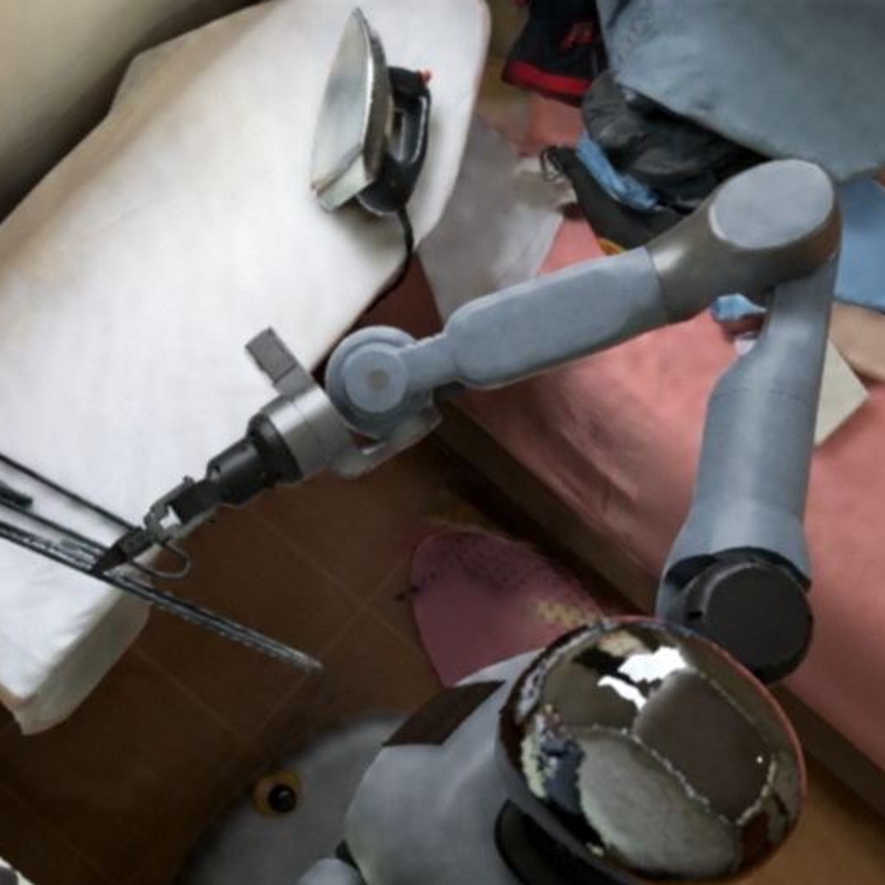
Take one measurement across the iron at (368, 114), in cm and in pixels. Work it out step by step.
Physical size ≈ 12.1 cm
Endpoints: (320, 105), (427, 126)
Apparent size = √((427 - 320)² + (126 - 105)²) = 109 px
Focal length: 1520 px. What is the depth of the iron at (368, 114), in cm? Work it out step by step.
Distance = focal length · physical size / apparent size = 1520 · 12.1 / 109 = 168.7 cm
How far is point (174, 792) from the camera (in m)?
2.31
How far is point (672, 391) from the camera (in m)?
1.97
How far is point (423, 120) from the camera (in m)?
1.68
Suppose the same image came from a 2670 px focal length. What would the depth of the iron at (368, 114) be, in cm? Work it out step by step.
Distance = focal length · physical size / apparent size = 2670 · 12.1 / 109 = 296.4 cm
